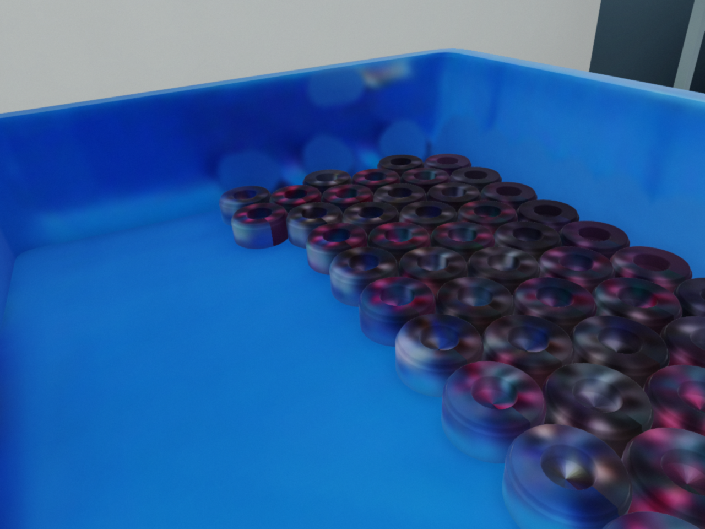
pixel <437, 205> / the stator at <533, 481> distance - 19.5 centimeters
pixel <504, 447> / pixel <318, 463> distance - 6.3 centimeters
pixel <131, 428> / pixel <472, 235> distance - 19.3 centimeters
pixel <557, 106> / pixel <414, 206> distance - 10.3 centimeters
